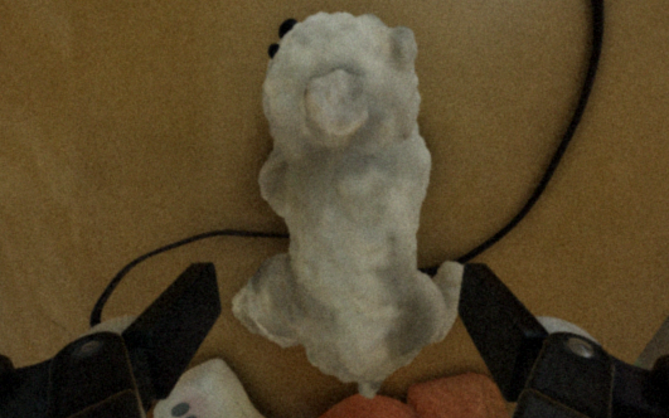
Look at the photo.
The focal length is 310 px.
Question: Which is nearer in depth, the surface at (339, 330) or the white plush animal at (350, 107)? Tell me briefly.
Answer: It looks like the white plush animal at (350, 107) is nearer.

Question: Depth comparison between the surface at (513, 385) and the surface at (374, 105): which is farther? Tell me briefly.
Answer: That's the surface at (374, 105).

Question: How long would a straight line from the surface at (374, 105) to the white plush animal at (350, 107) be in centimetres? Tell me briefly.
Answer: About 1.8cm.

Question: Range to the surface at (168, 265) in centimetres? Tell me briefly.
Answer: Close to 21.6cm.

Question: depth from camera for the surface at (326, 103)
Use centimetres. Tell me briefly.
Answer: The depth is 8.9cm.

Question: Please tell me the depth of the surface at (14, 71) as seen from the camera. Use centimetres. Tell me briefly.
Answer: 18.3cm, roughly.

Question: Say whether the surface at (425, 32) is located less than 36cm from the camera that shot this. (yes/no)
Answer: yes

